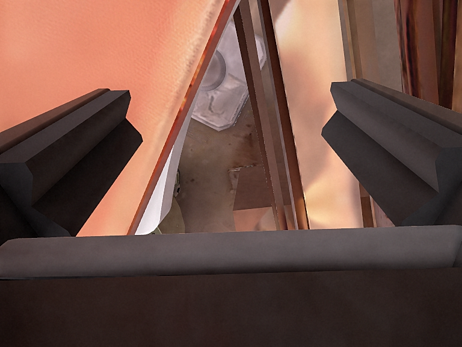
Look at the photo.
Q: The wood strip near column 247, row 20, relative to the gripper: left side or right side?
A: Right
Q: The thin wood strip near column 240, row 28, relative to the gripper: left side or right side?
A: Right
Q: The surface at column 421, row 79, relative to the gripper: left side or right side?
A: Right
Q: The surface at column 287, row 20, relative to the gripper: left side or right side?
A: Right
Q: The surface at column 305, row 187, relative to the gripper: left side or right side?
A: Right
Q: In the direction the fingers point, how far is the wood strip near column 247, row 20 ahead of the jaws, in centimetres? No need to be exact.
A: 23 cm
